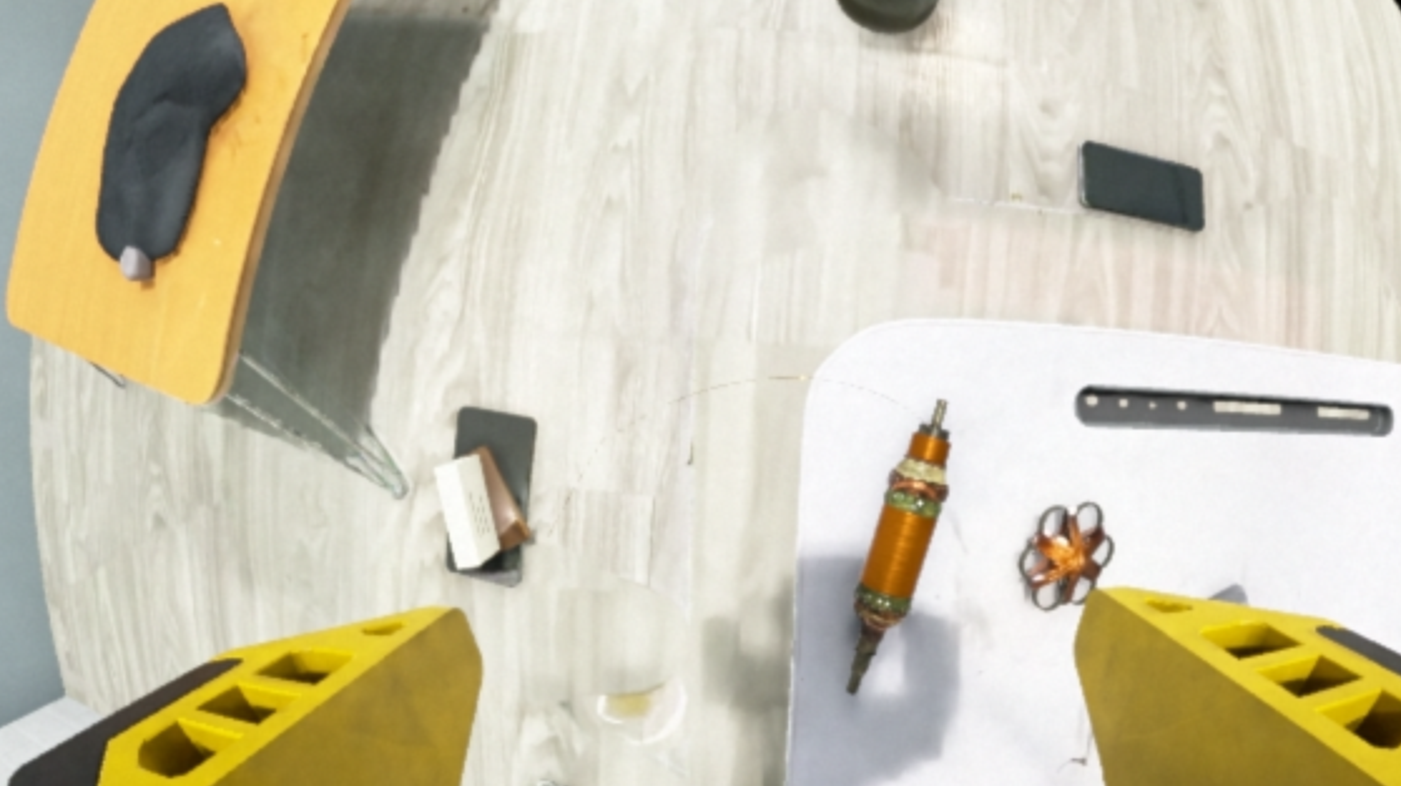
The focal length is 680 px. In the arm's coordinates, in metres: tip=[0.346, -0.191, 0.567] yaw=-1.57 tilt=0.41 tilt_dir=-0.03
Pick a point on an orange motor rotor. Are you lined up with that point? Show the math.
Orange motor rotor: at (910, 523)
Spot straight below the gripper: (769, 430)
Offset right in the picture ≈ 0.067 m
Offset up in the picture ≈ -0.030 m
Picture right, in the arm's axes = (cos(yaw), sin(yaw)) = (cos(-1.57), sin(-1.57)) = (0.001, -1.000)
Picture up, in the arm's axes = (-sin(yaw), cos(yaw)) = (1.000, 0.001)
Move = offset right × picture right + offset up × picture up = 0.067 × (0.001, -1.000) + (-0.030) × (1.000, 0.001) = (-0.030, -0.067) m
Target = tip + move = (0.346, -0.191) + (-0.030, -0.067) = (0.316, -0.258) m
Length of the move = √((-0.030)² + (-0.067)²) = 0.073 m
Lined up (within 0.02 m)? 0.073 ≥ 0.02, so no
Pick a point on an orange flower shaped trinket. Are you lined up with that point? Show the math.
Orange flower shaped trinket: at (1068, 543)
Spot straight below the gripper: (769, 430)
Offset right in the picture ≈ 0.157 m
Offset up in the picture ≈ -0.048 m
Picture right, in the arm's axes = (cos(yaw), sin(yaw)) = (cos(-1.57), sin(-1.57)) = (0.001, -1.000)
Picture up, in the arm's axes = (-sin(yaw), cos(yaw)) = (1.000, 0.001)
Move = offset right × picture right + offset up × picture up = 0.157 × (0.001, -1.000) + (-0.048) × (1.000, 0.001) = (-0.048, -0.157) m
Target = tip + move = (0.346, -0.191) + (-0.048, -0.157) = (0.298, -0.348) m
Length of the move = √((-0.048)² + (-0.157)²) = 0.164 m
Lined up (within 0.02 m)? 0.164 ≥ 0.02, so no
